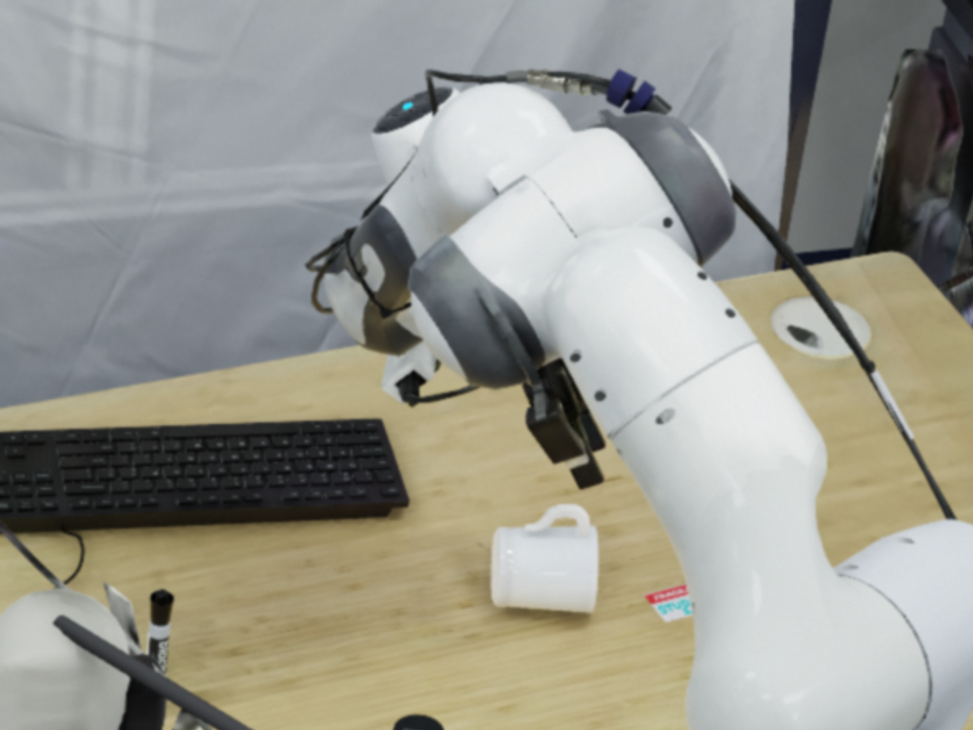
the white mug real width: 0.09m
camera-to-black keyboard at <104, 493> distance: 2.97m
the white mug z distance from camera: 2.92m
